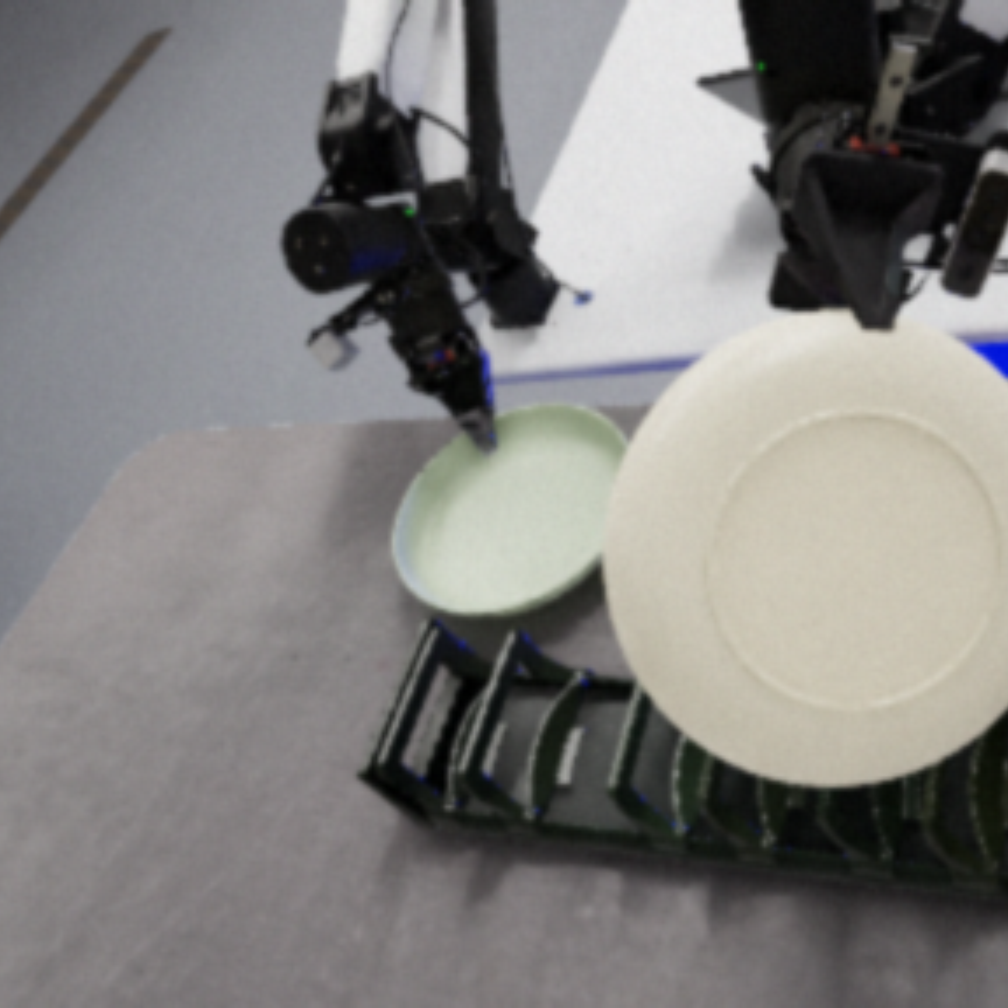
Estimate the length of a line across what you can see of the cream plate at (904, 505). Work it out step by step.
True size ≈ 19.1 cm
Edge pixels: (836, 308), (836, 787)
Size in pixels = 787 - 308 = 479 px
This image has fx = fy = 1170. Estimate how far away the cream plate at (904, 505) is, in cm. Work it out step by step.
Depth = focal length * true size / size in pixels = 1170 * 19.1 / 479 = 46.7 cm
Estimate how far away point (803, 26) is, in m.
0.53
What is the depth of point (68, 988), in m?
0.78
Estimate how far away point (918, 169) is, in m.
0.48
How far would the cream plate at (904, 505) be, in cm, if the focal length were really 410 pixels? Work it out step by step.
Depth = focal length * true size / size in pixels = 410 * 19.1 / 479 = 16.3 cm
